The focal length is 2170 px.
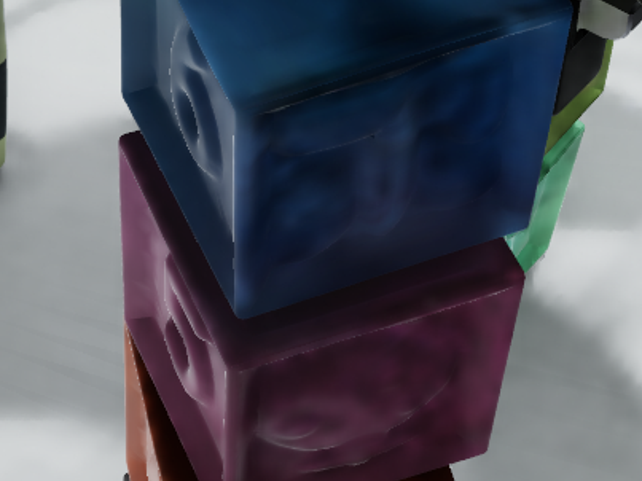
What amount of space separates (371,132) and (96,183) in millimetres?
260

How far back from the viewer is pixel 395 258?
0.353m

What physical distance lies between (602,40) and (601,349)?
0.105m

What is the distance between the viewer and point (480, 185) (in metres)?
0.350

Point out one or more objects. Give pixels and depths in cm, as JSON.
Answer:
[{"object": "blue block", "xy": [285, 42], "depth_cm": 31.8}]

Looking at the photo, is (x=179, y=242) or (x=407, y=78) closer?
(x=407, y=78)

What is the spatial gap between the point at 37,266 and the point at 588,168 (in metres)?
0.153

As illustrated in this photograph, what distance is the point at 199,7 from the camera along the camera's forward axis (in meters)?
0.316

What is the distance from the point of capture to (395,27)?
1.051 feet

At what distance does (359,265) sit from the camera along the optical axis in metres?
0.351

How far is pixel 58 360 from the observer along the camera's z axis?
53.8cm

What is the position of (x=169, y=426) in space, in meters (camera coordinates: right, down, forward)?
(-0.028, 0.034, 0.398)

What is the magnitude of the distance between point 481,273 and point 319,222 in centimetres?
3.6

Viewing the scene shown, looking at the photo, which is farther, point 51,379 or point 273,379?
point 51,379

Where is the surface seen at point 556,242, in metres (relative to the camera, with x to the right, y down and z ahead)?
(0.062, 0.001, 0.576)

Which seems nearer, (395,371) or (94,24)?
(395,371)

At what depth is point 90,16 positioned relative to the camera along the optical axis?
0.617 meters

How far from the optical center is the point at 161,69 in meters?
0.360
